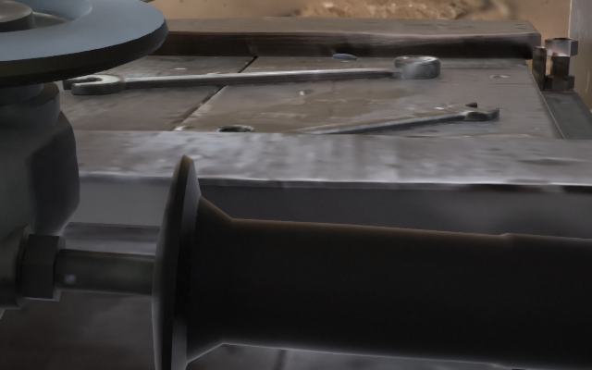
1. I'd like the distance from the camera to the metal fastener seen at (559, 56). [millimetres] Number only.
731
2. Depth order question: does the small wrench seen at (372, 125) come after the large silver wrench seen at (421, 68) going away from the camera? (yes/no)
No.
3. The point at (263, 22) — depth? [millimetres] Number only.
805
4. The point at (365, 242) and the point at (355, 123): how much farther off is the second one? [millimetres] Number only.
283
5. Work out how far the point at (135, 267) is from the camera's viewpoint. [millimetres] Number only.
232
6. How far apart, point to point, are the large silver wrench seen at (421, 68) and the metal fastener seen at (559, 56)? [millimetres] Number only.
132
